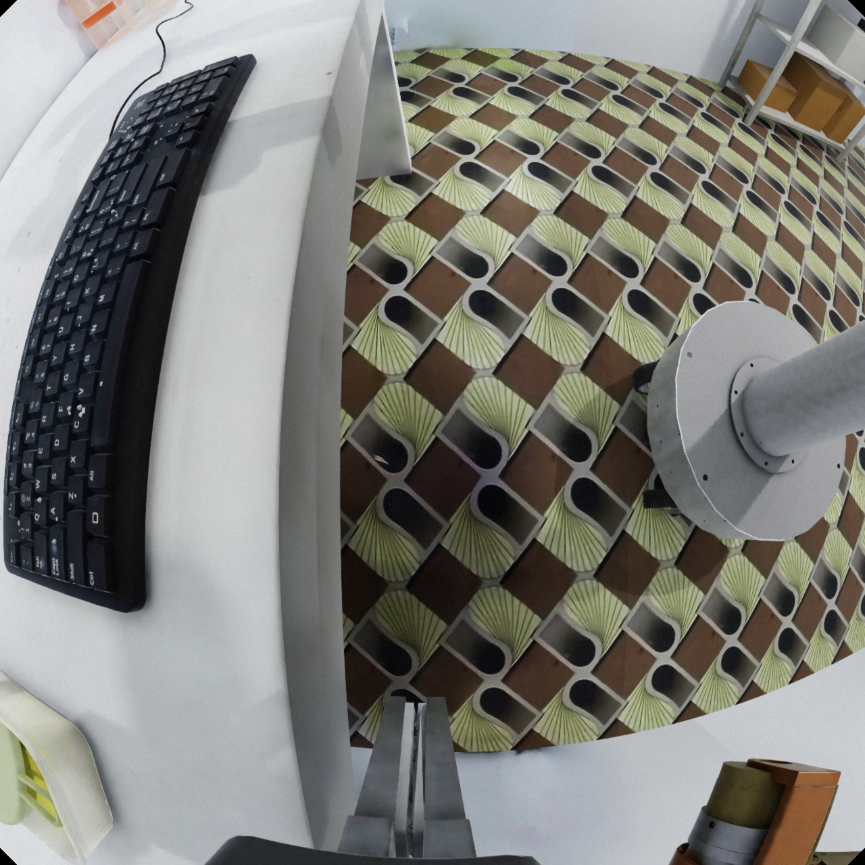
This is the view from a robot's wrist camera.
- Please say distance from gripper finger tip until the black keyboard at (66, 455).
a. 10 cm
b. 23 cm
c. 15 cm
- b
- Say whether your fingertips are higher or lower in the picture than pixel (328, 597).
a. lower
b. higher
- a
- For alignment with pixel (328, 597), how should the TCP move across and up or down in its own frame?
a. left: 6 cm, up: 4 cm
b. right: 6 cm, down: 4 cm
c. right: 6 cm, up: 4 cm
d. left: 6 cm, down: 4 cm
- d
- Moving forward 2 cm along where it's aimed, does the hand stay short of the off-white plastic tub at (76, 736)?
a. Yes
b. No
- a
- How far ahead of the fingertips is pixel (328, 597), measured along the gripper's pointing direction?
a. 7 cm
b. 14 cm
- b
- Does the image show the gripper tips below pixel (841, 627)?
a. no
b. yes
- b
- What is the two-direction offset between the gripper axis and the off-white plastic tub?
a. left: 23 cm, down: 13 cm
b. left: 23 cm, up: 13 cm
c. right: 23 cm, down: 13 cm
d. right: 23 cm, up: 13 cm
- a
